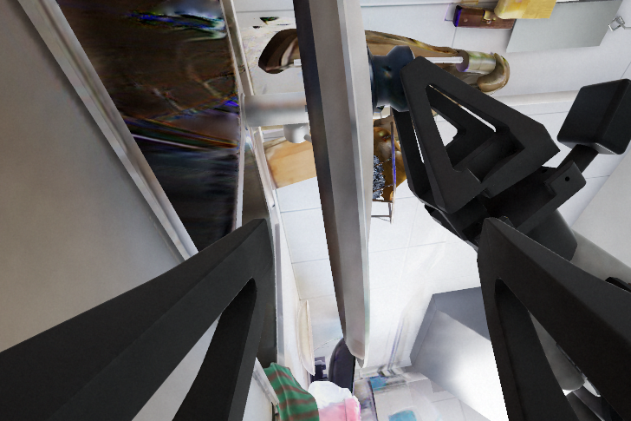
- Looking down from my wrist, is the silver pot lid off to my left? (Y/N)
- Y
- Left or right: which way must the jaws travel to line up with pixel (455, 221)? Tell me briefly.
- Right, as far as I can tell.
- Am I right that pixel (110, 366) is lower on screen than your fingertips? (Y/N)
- Y.
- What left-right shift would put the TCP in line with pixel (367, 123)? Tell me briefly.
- For pixel (367, 123): 0.1 inches left.
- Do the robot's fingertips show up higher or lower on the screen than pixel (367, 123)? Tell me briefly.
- The robot's fingertips are lower in the frame.
